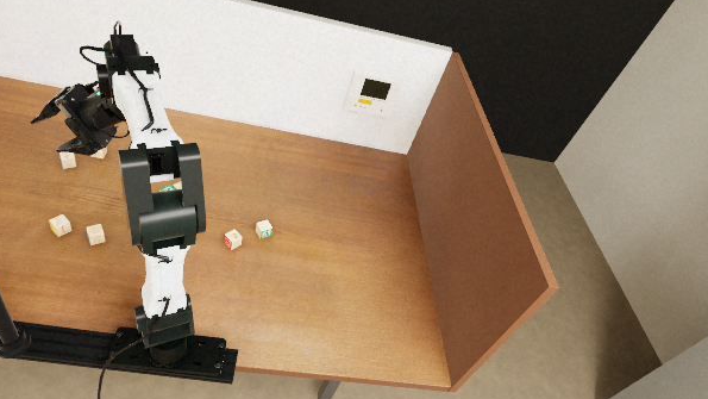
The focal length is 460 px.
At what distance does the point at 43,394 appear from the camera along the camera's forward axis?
141.8 centimetres

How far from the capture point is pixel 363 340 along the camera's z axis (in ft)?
3.301

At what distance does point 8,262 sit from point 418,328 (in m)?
0.874

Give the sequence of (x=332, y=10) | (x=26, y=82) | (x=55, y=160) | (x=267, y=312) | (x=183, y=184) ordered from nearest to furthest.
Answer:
(x=183, y=184)
(x=267, y=312)
(x=55, y=160)
(x=26, y=82)
(x=332, y=10)

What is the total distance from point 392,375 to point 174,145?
665 mm

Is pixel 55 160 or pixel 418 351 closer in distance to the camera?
pixel 418 351

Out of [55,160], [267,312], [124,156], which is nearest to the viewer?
[124,156]

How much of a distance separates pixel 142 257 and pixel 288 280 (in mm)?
326

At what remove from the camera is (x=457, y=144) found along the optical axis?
1141 millimetres

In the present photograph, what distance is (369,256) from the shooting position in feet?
3.851

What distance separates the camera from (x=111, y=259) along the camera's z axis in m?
0.976

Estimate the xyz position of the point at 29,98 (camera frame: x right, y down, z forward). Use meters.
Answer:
(-0.908, -0.282, 1.245)

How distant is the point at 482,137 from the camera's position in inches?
40.09

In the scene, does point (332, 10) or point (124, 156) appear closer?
point (124, 156)

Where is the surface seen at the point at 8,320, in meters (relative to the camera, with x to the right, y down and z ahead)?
(-0.566, 0.199, 0.740)

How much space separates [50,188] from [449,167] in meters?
0.964

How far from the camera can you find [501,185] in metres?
0.911

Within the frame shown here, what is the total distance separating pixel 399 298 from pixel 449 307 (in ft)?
0.396

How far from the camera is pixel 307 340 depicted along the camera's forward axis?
971 millimetres

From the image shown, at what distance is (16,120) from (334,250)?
35.72 inches

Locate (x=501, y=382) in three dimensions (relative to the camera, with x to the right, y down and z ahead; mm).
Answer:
(589, 732, 1886)

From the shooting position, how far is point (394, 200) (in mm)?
1347
